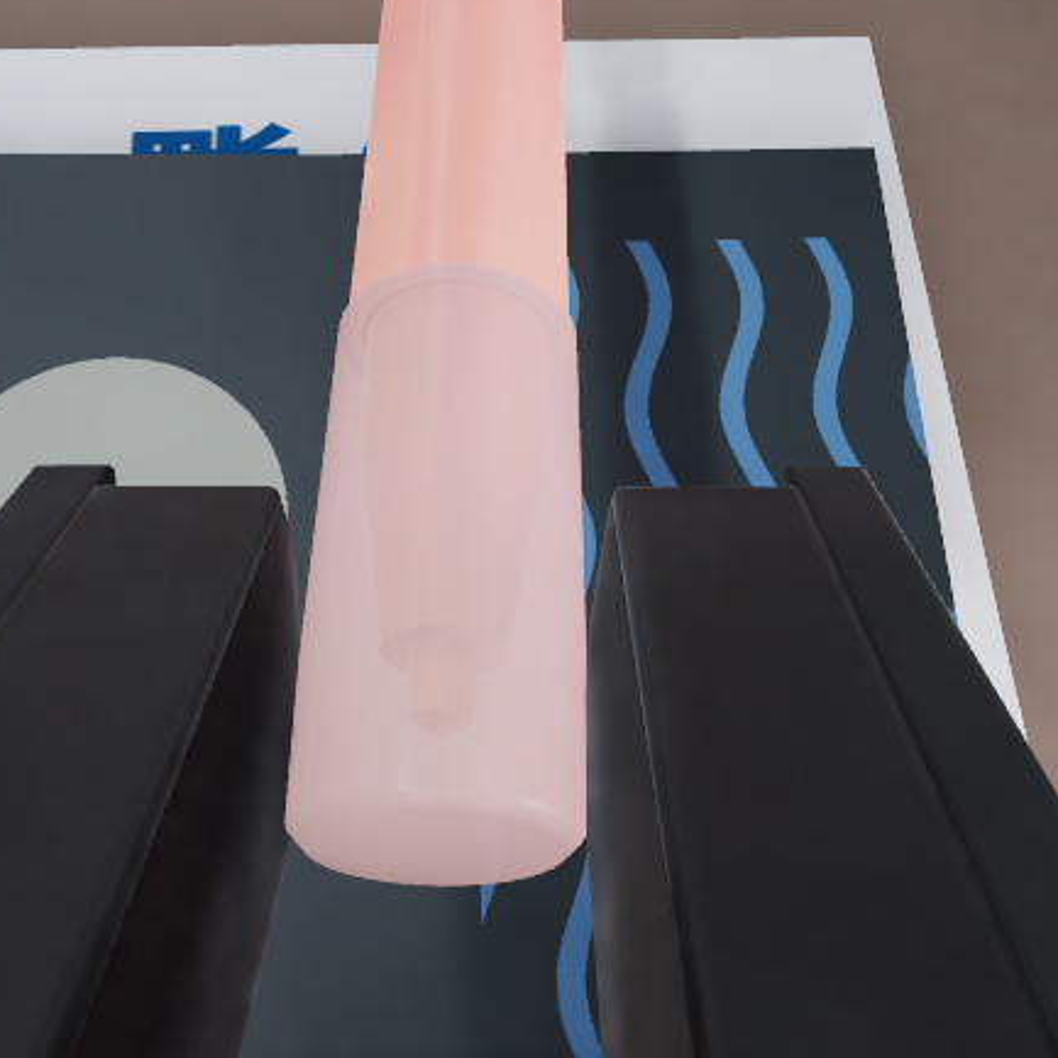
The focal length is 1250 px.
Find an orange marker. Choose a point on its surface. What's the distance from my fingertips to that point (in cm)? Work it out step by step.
Where the fingertips would meet: pixel (449, 618), depth ≈ 7.8 cm
Orange marker: pixel (448, 182), depth ≈ 7.9 cm
Forward = object depth − fingertip depth = 7.9 − 7.8 = 0.1 cm
Right of the fingertips ≈ 0.0 cm
Down from the fingertips ≈ -2.7 cm
Distance = √(forward² + right² + down²) = √(0.1² + 0.0² + (-2.7)²) = 2.7 cm
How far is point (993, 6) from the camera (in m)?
0.271
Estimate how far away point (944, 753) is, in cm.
5.0
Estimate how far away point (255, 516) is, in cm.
6.9
